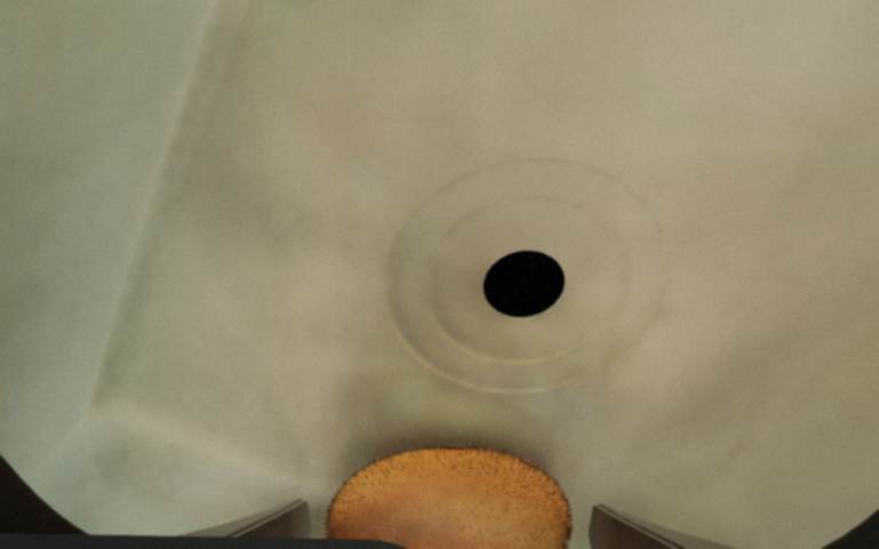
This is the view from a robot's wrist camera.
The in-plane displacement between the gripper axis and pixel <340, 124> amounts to 22 mm left and 99 mm up.
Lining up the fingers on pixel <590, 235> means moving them 30 mm right and 74 mm up.
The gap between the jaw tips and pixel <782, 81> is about 124 mm.
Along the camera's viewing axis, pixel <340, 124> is 115 mm out.
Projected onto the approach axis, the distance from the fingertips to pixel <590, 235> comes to 13 mm.
